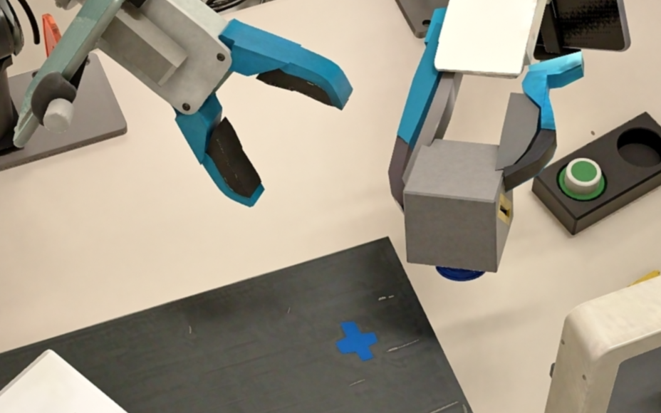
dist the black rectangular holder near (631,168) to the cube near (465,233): 1.3 ft.
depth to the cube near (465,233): 4.8 ft.
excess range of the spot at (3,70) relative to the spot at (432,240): 0.9 ft.
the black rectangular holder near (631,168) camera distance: 5.9 ft.
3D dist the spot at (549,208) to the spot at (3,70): 1.7 ft.
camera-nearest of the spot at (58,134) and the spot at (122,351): The spot at (122,351).
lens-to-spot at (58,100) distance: 4.4 ft.
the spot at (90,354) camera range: 5.0 ft.
